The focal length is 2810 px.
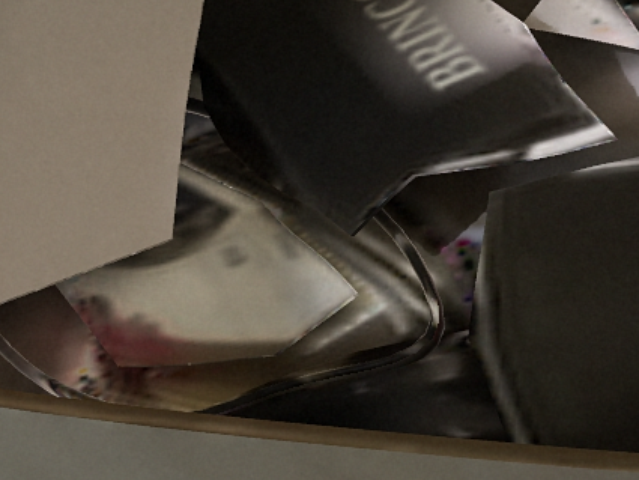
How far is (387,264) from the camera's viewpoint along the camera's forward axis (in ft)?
1.40

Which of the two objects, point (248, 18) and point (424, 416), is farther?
point (248, 18)

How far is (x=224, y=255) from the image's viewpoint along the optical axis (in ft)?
1.41

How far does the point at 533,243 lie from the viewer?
1.327 ft

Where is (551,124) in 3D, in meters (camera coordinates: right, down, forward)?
(0.034, -0.017, 0.414)

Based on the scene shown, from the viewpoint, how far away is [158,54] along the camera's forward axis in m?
0.44

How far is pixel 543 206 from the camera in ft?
1.34

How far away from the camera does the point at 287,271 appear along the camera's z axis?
42.4 centimetres

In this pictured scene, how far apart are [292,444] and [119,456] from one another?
2.2 centimetres

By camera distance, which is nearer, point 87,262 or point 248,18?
point 87,262

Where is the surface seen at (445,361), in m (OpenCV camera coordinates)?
(0.018, 0.018, 0.405)

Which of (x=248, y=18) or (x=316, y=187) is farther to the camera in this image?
(x=248, y=18)

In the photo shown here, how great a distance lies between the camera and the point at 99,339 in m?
0.42

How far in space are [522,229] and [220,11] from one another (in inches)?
2.80

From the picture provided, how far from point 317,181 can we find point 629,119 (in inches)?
2.01

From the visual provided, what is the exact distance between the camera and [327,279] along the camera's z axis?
1.379 feet

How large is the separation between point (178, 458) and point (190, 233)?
138 millimetres

